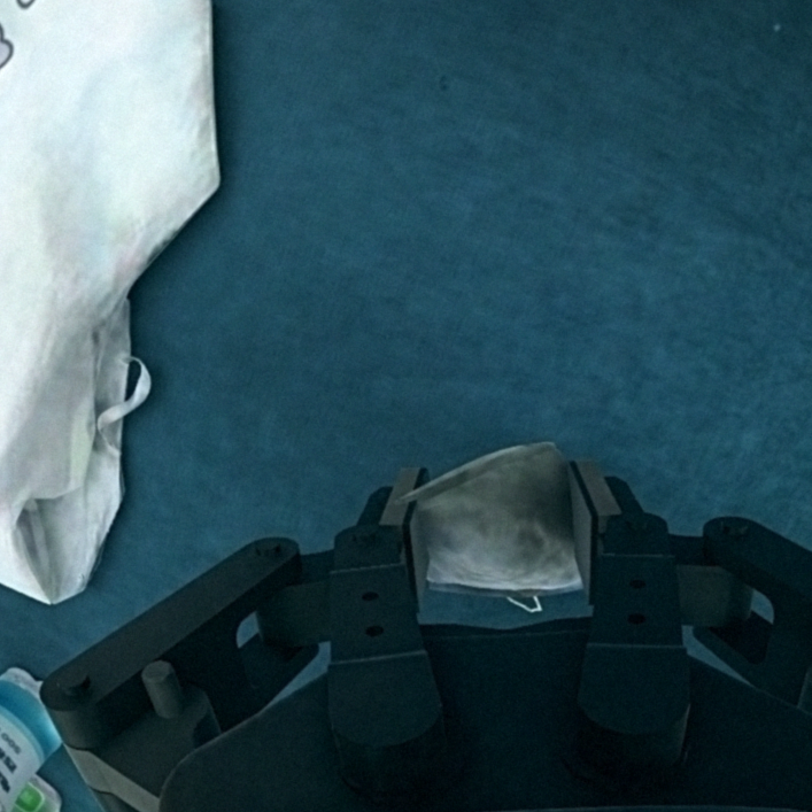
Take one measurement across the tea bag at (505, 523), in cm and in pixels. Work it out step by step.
True size ≈ 3.7 cm
Endpoints: (422, 534), (572, 515)
Apparent size = √((572 − 422)² + (534 − 515)²) = 151 px
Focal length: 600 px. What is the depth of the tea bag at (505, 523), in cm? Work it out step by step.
Distance from the camera = focal length × true size ÷ apparent size = 600 × 3.7 ÷ 151 = 14.7 cm
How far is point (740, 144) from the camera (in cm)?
23.1
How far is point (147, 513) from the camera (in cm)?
26.1
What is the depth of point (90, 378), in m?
0.22
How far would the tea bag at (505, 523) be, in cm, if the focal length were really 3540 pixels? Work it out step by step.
Distance from the camera = focal length × true size ÷ apparent size = 3540 × 3.7 ÷ 151 = 86.7 cm
